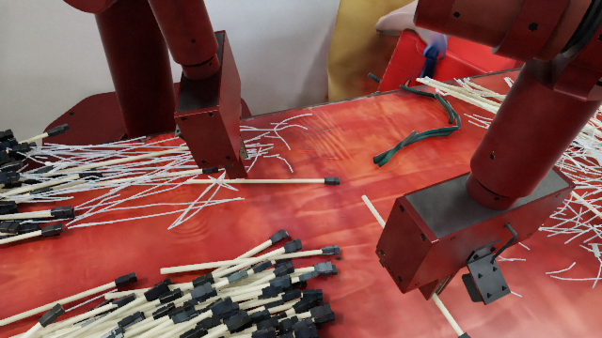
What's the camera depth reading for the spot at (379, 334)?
Roughly 45.4 cm.

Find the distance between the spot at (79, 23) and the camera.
Depth: 114.5 cm.

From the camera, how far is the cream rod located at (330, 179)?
Approximately 58.5 cm.

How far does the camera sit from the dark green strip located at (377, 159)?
Somewhere near 62.1 cm.

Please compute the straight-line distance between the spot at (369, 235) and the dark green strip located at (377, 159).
12.9 cm

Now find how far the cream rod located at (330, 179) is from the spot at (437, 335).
Estimated: 23.1 cm.

